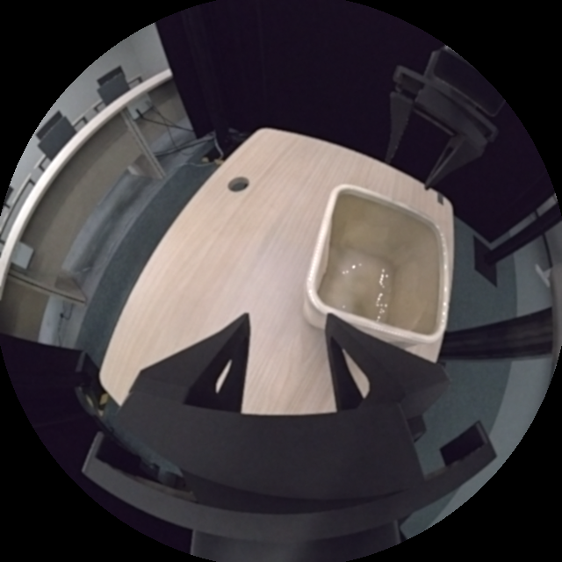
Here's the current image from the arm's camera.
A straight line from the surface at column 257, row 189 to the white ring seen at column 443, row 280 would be 37.6cm long.
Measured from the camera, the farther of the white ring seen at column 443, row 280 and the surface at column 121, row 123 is the surface at column 121, row 123.
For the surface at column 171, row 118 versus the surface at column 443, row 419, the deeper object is the surface at column 171, row 118.
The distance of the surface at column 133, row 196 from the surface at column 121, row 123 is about 68.2cm.
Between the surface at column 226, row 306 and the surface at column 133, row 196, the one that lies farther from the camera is the surface at column 133, row 196.
